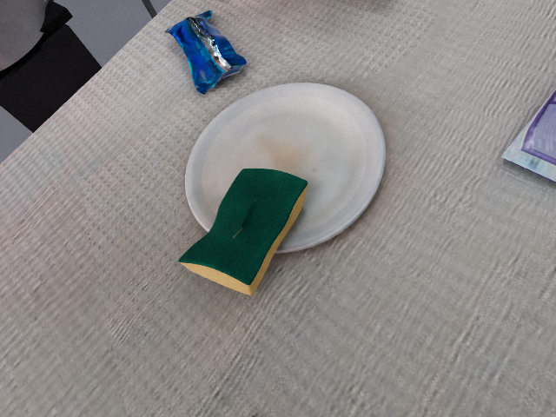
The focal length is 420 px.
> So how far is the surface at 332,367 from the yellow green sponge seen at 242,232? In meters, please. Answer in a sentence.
The direct distance between the surface at 332,367 and the yellow green sponge seen at 242,232 works out to 0.112m.
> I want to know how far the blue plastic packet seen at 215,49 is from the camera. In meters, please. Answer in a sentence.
The blue plastic packet seen at 215,49 is at a depth of 0.440m.
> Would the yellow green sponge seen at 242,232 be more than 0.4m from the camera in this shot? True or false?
False.
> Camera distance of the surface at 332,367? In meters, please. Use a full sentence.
The distance from the camera to the surface at 332,367 comes out to 0.290m.
